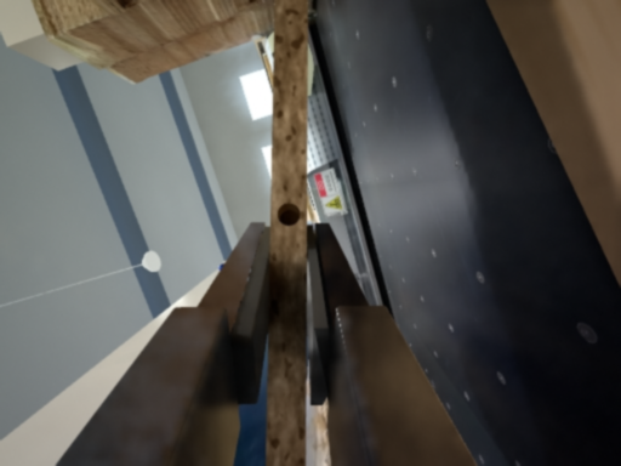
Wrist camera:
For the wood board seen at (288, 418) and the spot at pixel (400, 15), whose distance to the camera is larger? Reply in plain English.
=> It's the spot at pixel (400, 15).
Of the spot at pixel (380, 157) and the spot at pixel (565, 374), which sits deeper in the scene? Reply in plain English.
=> Farther: the spot at pixel (380, 157)
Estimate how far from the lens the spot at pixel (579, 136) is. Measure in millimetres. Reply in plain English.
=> Looks like 87 millimetres.
